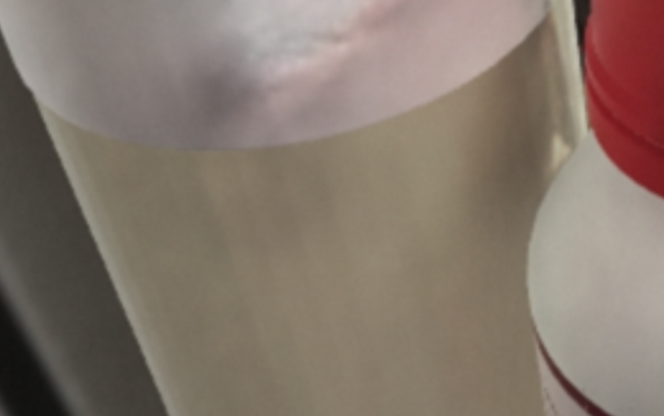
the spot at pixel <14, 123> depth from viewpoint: 166mm
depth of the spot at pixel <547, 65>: 143mm
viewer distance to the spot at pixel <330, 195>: 135mm
